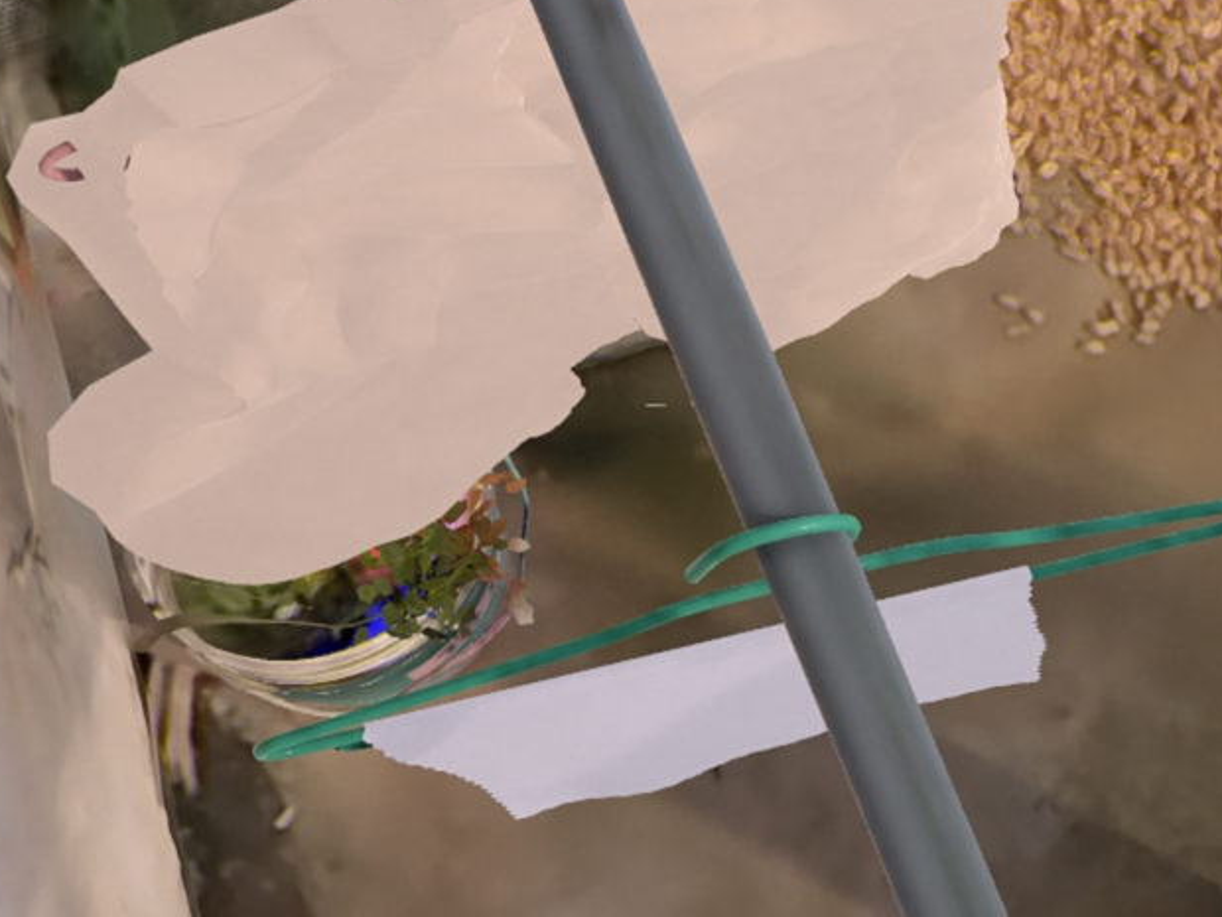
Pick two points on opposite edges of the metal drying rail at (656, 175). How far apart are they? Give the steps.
Actual size ≈ 3.0 cm
Edges: (609, 195), (691, 161)
Size in pixels = √((691 − 609)² + (195 − 161)²) = 89 px
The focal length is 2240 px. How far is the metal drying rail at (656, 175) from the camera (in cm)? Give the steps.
Depth = focal length × actual size / size in pixels = 2240 × 3.0 / 89 = 75.5 cm
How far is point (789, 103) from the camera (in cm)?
106.4
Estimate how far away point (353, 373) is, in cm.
114.6
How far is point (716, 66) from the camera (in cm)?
98.5
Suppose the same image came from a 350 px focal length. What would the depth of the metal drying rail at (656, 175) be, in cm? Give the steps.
Depth = focal length × actual size / size in pixels = 350 × 3.0 / 89 = 11.8 cm
